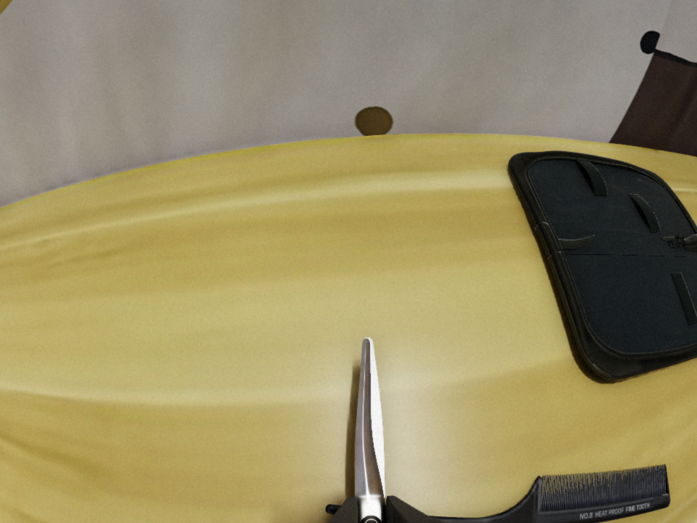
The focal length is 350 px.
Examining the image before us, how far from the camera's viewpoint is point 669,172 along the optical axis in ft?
0.90

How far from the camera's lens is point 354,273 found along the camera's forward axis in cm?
19.5

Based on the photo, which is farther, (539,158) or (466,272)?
(539,158)

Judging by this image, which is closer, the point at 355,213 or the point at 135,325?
the point at 135,325

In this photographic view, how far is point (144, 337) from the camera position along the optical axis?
17.1 centimetres

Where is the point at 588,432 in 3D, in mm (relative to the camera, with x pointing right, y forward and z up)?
(129, 139, -90)

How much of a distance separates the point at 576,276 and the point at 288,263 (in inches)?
7.00

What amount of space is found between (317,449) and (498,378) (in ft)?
0.32

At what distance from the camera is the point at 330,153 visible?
0.842ft

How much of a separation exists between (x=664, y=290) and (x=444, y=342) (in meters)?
0.18

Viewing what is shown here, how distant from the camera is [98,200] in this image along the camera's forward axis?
23.6 centimetres

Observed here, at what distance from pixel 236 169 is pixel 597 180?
28.9 centimetres

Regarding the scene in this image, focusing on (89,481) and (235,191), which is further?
(235,191)

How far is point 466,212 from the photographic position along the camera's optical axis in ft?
0.73

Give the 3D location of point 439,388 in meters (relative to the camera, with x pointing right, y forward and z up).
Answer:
(0.045, 0.158, -0.062)

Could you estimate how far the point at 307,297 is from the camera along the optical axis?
7.35 inches

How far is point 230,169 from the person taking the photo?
0.815 ft
